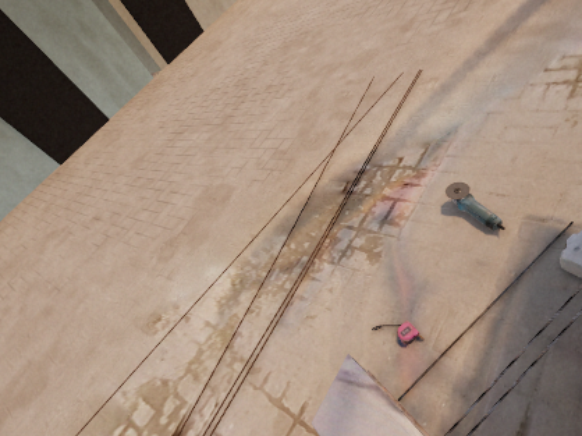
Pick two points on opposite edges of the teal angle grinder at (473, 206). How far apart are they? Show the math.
Actual span ≈ 27.9 cm
Edge pixels: (451, 183), (495, 230)
Span in pixels = √((495 - 451)² + (230 - 183)²) = 64 px
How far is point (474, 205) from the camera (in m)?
1.37
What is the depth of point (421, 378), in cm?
112.5
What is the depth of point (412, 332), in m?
1.20
